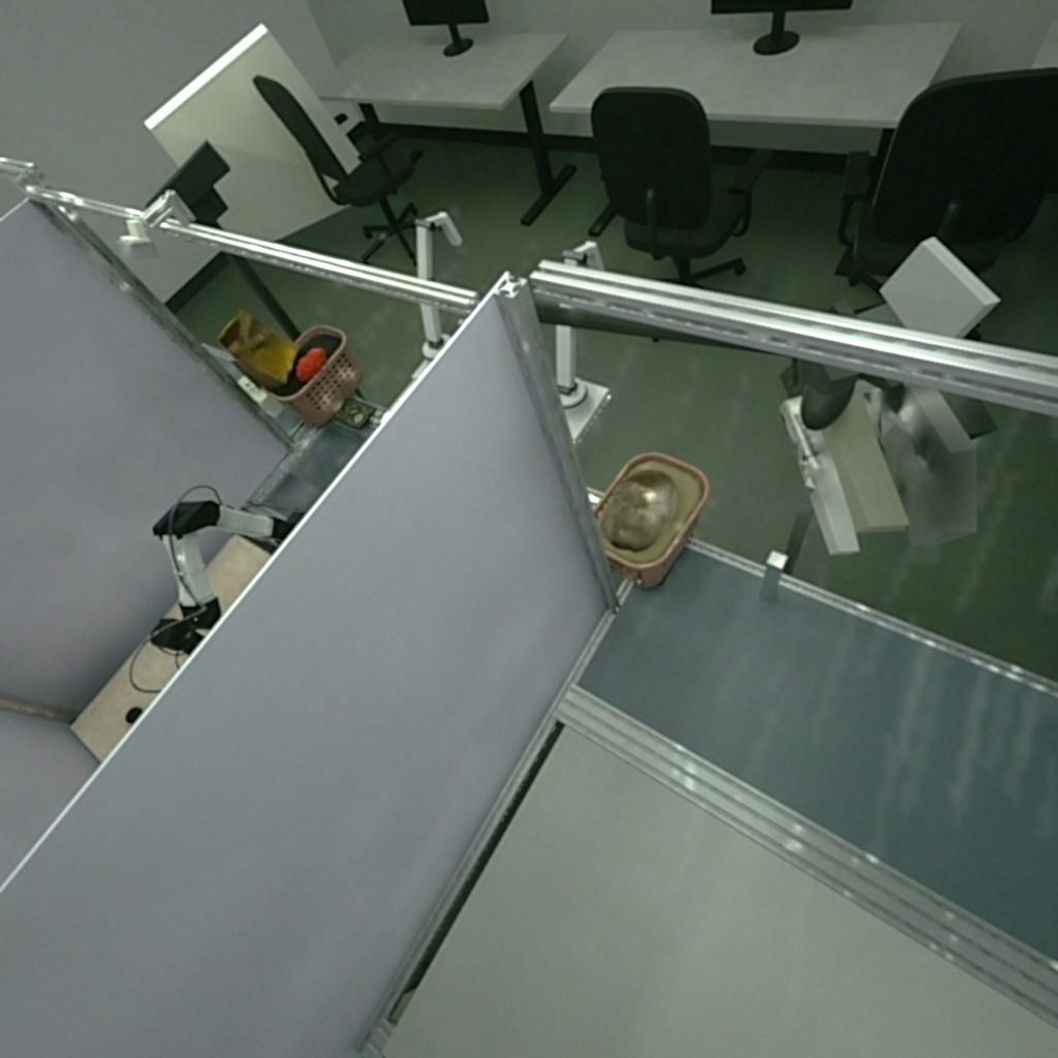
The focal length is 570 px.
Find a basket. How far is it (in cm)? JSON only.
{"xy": [304, 400], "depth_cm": 189.8}
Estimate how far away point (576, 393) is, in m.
1.655
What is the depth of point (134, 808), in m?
0.506
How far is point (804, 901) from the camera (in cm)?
106.1
